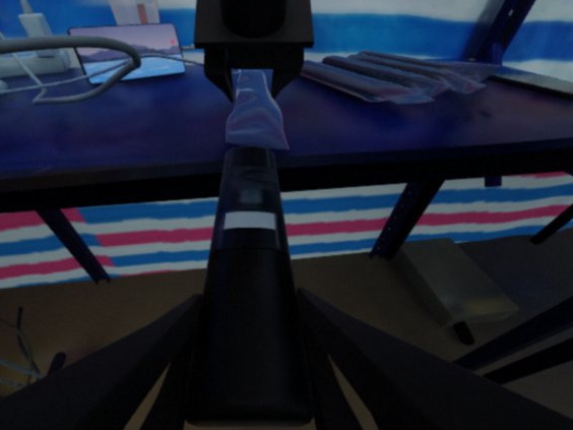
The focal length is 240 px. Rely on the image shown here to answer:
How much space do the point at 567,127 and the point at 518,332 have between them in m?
0.49

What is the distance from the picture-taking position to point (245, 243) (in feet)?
0.36

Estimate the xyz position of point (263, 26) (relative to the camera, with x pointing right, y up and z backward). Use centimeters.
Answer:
(-2.2, 15.3, -19.2)

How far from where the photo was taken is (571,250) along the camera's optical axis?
1.32 m

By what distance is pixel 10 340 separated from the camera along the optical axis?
0.66 m

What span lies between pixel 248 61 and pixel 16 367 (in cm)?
49.8

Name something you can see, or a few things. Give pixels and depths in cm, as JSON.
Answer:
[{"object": "clear plastic sleeve", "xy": [249, 110], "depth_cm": 23.5}, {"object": "black elongated block", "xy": [251, 295], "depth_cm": 9.0}, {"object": "white charger", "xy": [35, 20], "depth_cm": 31.7}, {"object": "dark cylinder", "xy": [246, 206], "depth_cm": 12.9}]

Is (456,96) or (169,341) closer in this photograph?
(169,341)

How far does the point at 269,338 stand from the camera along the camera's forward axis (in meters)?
0.08

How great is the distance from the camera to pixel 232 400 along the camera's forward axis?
0.214 feet

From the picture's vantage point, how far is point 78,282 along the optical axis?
32.92 inches

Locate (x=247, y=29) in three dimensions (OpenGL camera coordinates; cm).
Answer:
(-3.6, 15.2, -19.2)

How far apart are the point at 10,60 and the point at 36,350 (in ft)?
2.81

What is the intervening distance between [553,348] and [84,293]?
4.482ft

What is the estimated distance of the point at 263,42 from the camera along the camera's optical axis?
200 millimetres

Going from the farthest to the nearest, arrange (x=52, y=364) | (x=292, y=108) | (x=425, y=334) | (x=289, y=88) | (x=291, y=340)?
1. (x=425, y=334)
2. (x=52, y=364)
3. (x=289, y=88)
4. (x=292, y=108)
5. (x=291, y=340)

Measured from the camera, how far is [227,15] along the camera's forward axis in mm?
188
